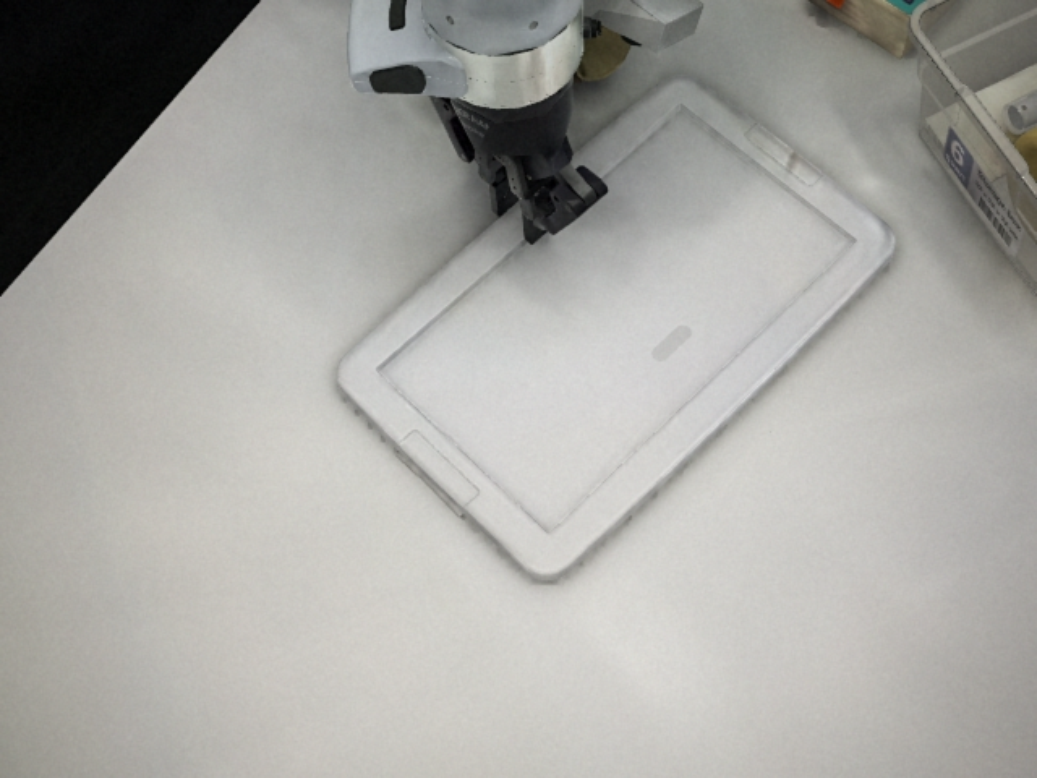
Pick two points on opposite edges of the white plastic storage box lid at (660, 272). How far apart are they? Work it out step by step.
Physical span ~ 34.0 cm
Edges: (429, 489), (792, 149)
Span in the image = sqrt((792 - 429)**2 + (489 - 149)**2) = 497 px
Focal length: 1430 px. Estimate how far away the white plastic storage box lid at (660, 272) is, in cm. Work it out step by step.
Distance = focal length * physical span / span in the image = 1430 * 34.0 / 497 = 97.8 cm
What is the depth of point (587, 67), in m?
0.97
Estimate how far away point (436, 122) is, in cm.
101.1
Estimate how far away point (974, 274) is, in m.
0.94
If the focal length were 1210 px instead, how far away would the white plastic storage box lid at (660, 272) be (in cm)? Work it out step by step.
Distance = focal length * physical span / span in the image = 1210 * 34.0 / 497 = 82.8 cm
